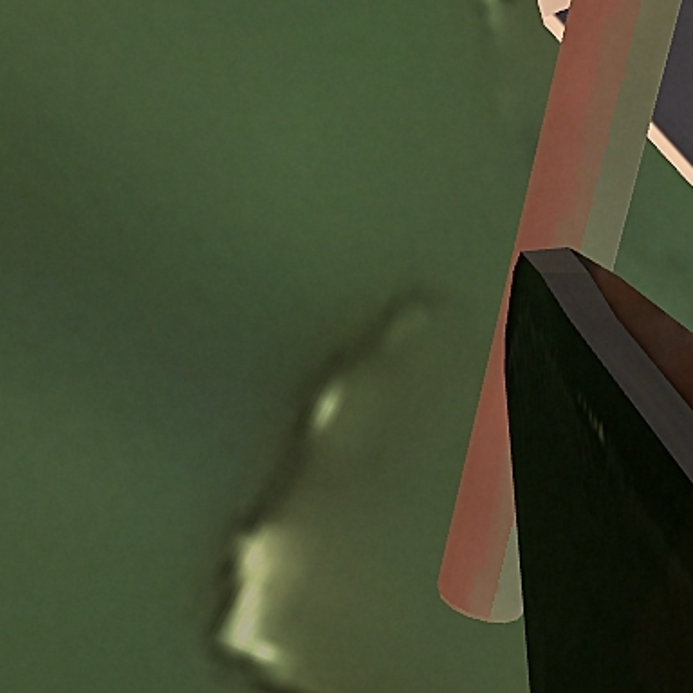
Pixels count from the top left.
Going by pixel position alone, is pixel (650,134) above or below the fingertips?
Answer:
above
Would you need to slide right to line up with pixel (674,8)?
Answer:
yes
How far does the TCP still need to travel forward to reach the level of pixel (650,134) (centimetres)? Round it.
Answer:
20 cm
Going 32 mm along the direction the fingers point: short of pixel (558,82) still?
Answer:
yes
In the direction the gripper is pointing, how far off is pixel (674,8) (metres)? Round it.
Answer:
0.06 m
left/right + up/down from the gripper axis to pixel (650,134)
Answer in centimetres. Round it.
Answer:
right: 11 cm; down: 3 cm
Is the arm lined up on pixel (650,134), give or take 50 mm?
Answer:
no
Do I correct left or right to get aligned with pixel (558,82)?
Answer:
right
